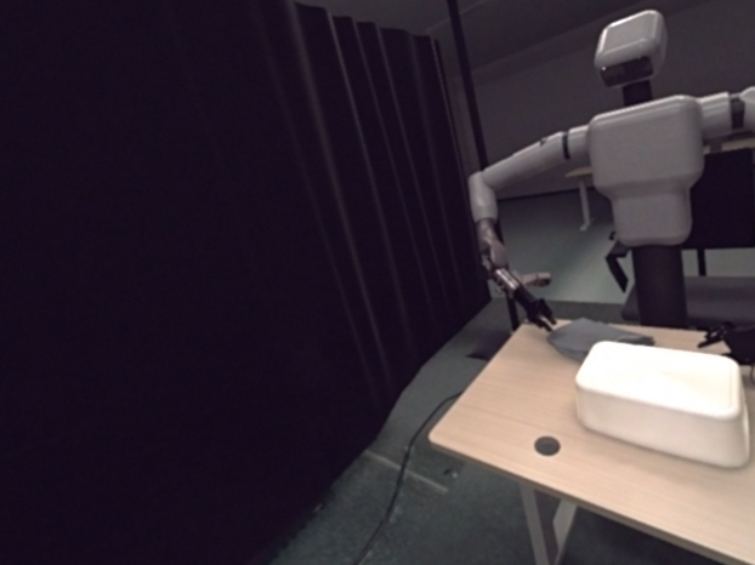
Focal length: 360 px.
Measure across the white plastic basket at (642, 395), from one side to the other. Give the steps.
Physical span ≈ 20.7 cm
Edges: (657, 450), (671, 349)
Span in pixels = sqrt((671 - 657)^2 + (450 - 349)^2) = 102 px
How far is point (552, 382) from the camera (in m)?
0.89
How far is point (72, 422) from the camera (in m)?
0.92
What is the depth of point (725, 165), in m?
1.67
